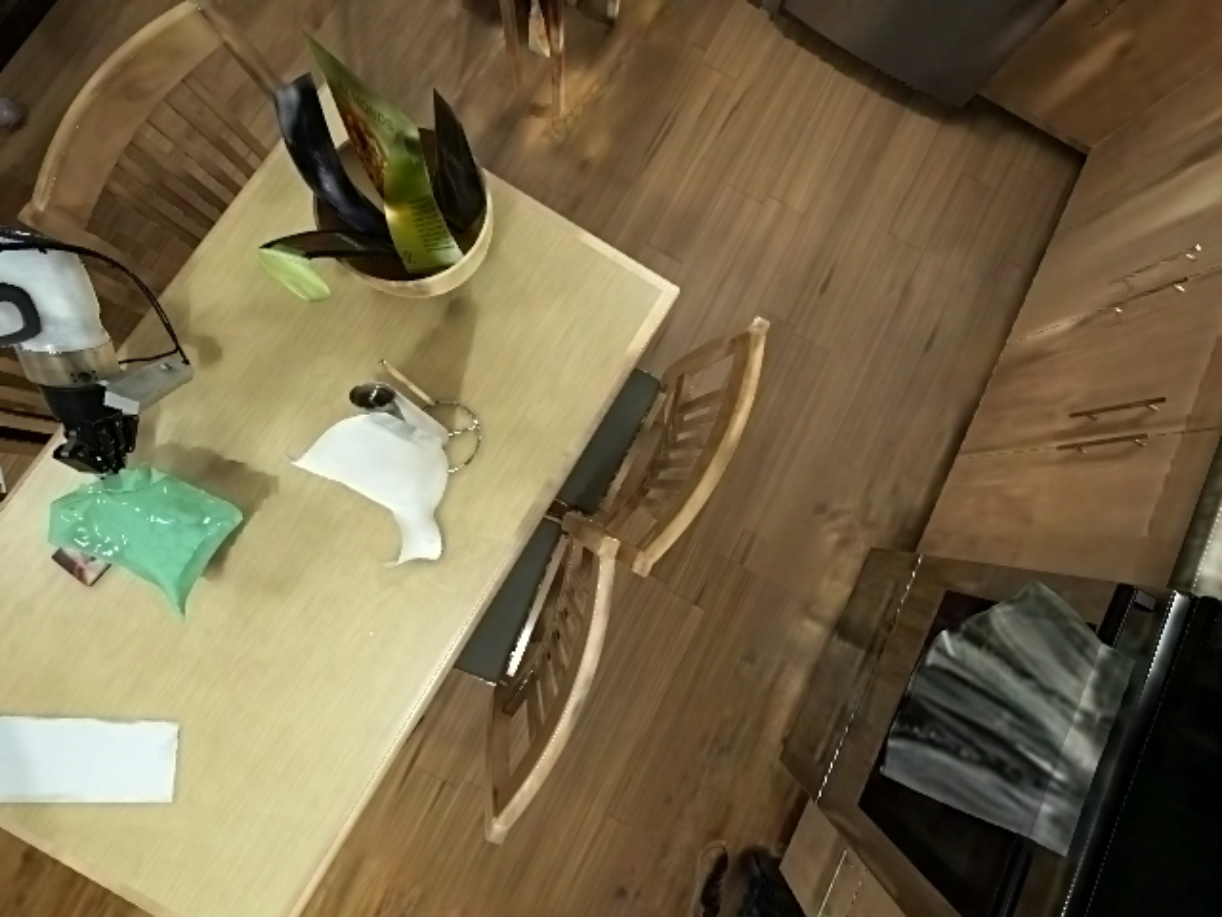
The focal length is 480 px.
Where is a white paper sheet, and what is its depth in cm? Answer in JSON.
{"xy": [54, 774], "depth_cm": 73.4}
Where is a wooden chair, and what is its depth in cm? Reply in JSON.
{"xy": [636, 388], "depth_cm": 120.1}
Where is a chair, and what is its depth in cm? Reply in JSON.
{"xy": [159, 62], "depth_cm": 77.2}
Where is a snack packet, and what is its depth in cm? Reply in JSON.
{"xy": [291, 253], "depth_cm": 63.2}
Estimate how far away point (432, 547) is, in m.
0.785
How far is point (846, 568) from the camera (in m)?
1.643
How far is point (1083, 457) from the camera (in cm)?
118.9
